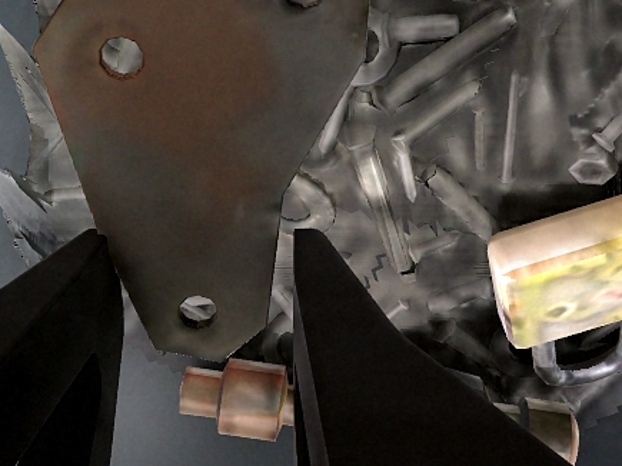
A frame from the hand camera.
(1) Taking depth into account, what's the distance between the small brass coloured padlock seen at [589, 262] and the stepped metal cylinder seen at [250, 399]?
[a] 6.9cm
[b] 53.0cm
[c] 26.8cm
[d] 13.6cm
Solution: [a]
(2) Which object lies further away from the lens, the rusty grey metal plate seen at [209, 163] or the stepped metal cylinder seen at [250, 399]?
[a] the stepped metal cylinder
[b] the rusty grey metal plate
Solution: [a]
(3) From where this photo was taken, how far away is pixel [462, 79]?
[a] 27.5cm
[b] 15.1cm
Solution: [b]
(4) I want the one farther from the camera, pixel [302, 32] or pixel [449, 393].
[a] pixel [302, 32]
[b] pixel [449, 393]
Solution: [a]
